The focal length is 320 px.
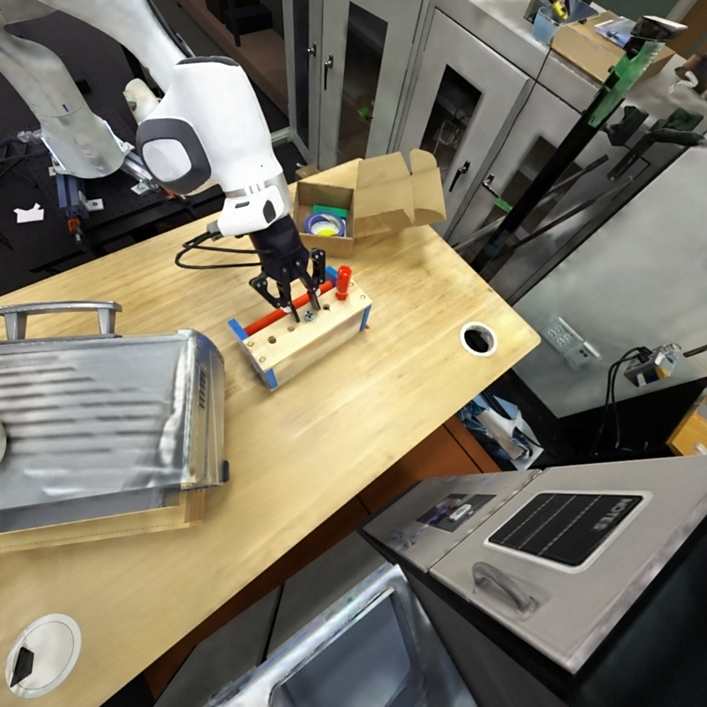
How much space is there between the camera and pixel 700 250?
81.9 centimetres

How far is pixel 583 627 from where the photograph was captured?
23.5cm

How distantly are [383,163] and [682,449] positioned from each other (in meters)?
1.11

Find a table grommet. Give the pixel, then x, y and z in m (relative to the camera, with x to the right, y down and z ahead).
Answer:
[491, 335], at (0.337, -0.043, 0.772)

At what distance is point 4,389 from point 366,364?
1.796 ft

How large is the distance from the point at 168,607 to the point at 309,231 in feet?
2.55

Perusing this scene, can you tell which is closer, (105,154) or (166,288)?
(166,288)

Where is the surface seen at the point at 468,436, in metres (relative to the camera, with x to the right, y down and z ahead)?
(0.488, 0.353, 1.338)

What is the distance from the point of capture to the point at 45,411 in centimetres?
35.9

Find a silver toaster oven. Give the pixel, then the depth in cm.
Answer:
(137,436), 36.1 cm

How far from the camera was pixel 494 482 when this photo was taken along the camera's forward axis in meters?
0.65

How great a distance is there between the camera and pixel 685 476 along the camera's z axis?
320mm

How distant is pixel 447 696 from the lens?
477 millimetres

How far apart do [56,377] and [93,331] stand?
0.35 meters

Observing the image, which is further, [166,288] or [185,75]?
[166,288]

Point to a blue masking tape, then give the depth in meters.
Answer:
(337,221), 0.810 meters

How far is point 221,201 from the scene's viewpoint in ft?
6.23

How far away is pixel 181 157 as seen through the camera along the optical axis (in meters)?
0.39

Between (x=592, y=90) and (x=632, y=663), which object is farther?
(x=592, y=90)

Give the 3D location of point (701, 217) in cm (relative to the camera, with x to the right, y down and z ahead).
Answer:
(86.6, -34.0, 78.5)
